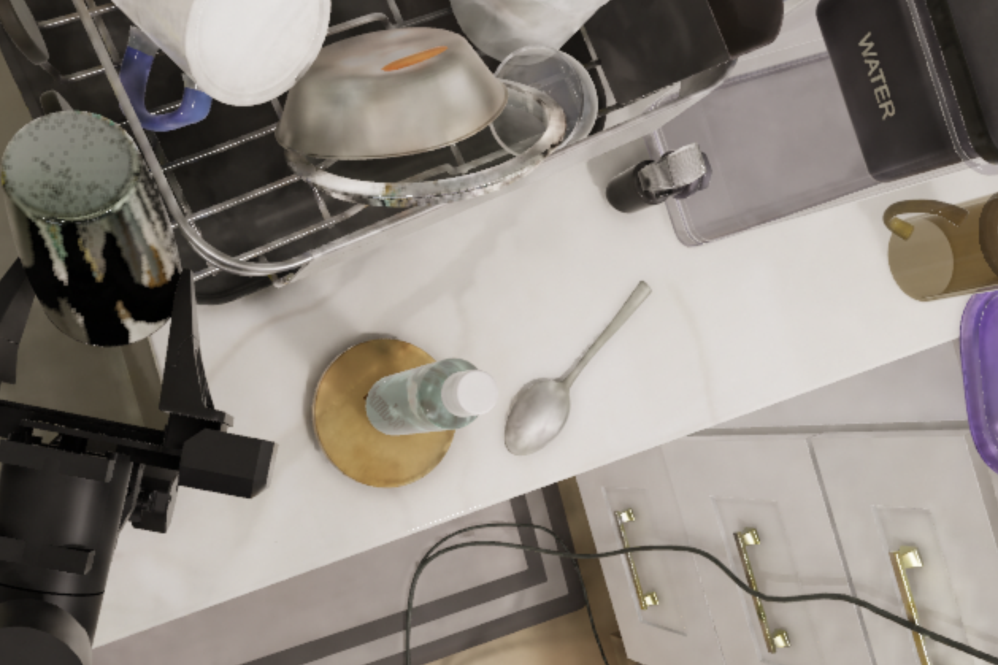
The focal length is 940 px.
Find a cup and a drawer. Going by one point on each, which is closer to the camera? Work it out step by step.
Cup: at (89, 262), depth ≈ 37.6 cm
Drawer: at (668, 607), depth ≈ 137.7 cm
Compare the depths: 37.6 < 137.7
Closer: cup
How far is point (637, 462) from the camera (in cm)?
134.1
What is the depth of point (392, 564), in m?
1.557
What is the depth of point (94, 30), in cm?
43.5
